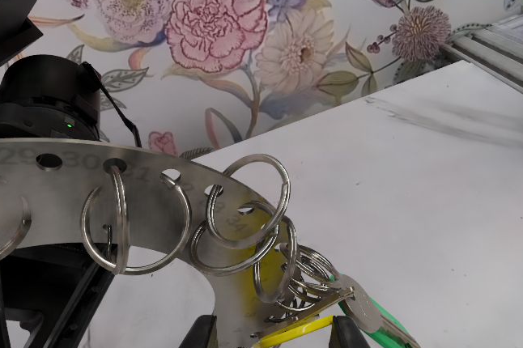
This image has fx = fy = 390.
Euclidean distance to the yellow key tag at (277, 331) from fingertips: 2.7 cm
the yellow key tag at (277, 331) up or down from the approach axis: down
